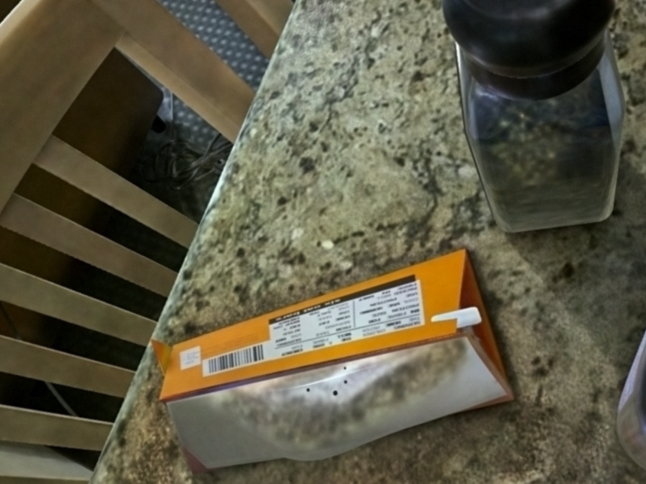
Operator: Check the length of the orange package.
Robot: About 15.6 cm
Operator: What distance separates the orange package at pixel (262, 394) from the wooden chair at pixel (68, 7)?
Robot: About 26.8 cm
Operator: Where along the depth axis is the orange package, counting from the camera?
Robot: About 31.8 cm
